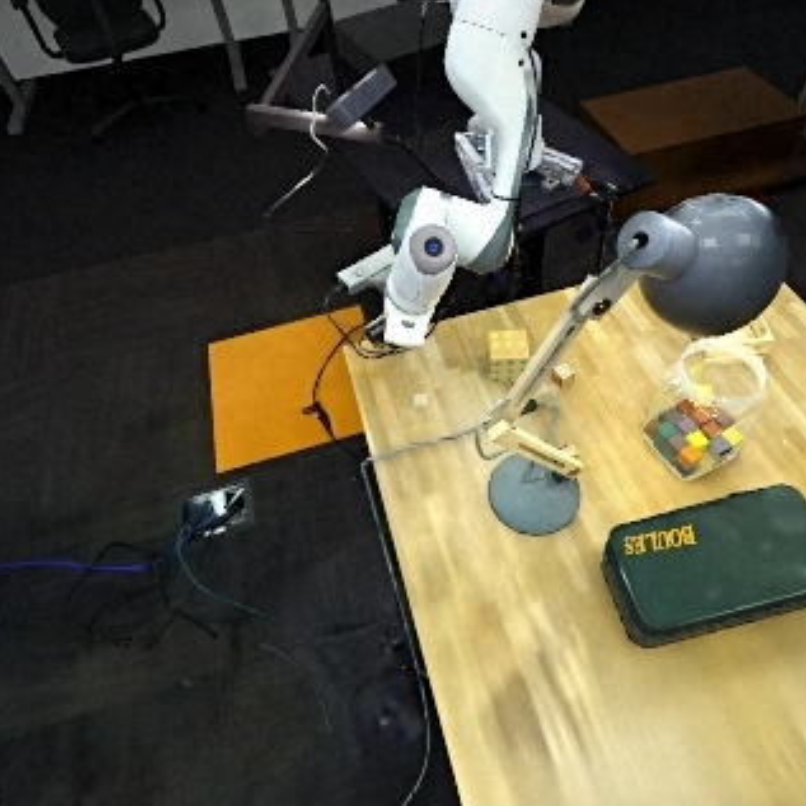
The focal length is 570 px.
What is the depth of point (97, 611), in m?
1.583
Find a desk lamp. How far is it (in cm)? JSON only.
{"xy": [685, 263], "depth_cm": 54.4}
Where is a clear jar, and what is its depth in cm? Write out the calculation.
Location: (695, 443)
Opposite edges: (668, 465), (742, 343)
Size in the image = √((742 − 668)² + (465 − 343)²) = 143 px
Real size ≈ 21.8 cm
Distance from the camera = focal length × real size / size in the image = 570 × 21.8 / 143 = 86.9 cm
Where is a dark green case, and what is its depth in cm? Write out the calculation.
Location: (667, 598)
Opposite edges: (709, 501), (739, 625)
Size in the image = √((739 − 709)² + (625 − 501)²) = 128 px
Real size ≈ 16.5 cm
Distance from the camera = focal length × real size / size in the image = 570 × 16.5 / 128 = 73.5 cm
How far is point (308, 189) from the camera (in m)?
2.778
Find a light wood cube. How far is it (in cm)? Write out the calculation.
Location: (504, 362)
Opposite edges: (508, 331), (508, 381)
Size in the image = 381 − 331 = 50 px
Real size ≈ 9.2 cm
Distance from the camera = focal length × real size / size in the image = 570 × 9.2 / 50 = 104.9 cm
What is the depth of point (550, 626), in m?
0.804
